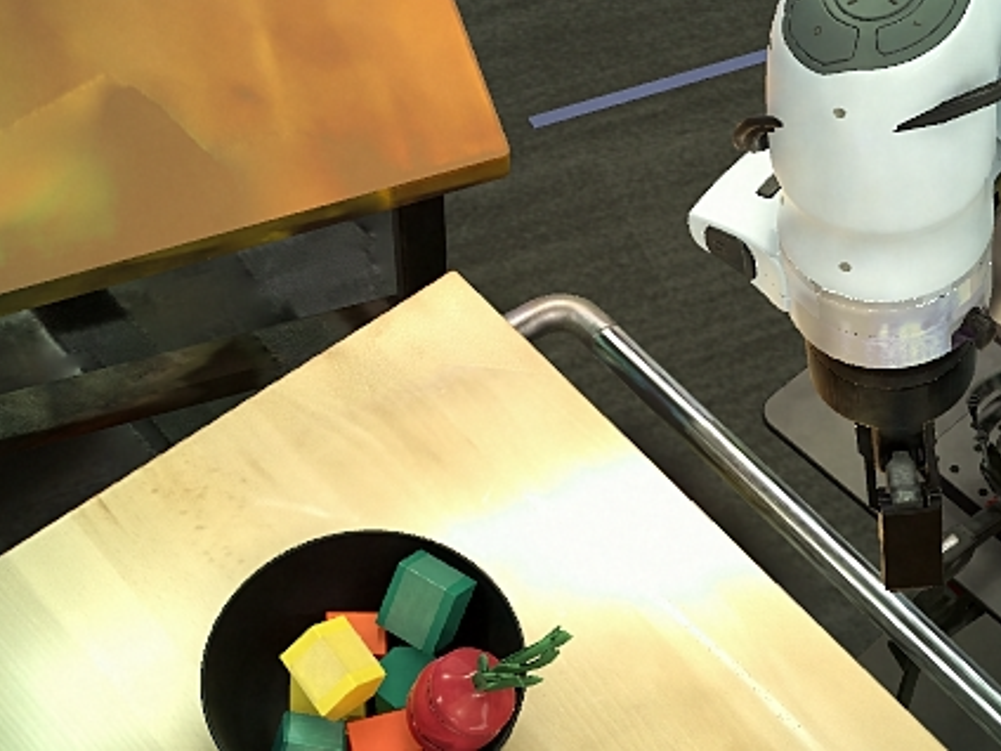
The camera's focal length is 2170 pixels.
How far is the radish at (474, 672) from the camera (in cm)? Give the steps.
Physical span ≈ 4.4 cm
Edge pixels: (450, 652), (514, 706)
Apparent span = √((514 - 450)² + (706 - 652)²) = 84 px
Distance = focal length × physical span / apparent span = 2170 × 4.4 / 84 = 113.7 cm
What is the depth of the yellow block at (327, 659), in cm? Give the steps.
Physical span ≈ 5.0 cm
Edge pixels: (306, 631), (361, 703)
Apparent span = √((361 - 306)² + (703 - 631)²) = 91 px
Distance = focal length × physical span / apparent span = 2170 × 5.0 / 91 = 119.2 cm
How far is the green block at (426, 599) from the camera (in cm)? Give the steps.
Physical span ≈ 4.7 cm
Edge pixels: (406, 641), (445, 562)
Apparent span = √((445 - 406)² + (641 - 562)²) = 88 px
Distance = focal length × physical span / apparent span = 2170 × 4.7 / 88 = 115.9 cm
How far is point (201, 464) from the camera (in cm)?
128.9
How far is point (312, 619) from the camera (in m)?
1.209
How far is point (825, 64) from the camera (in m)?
0.779
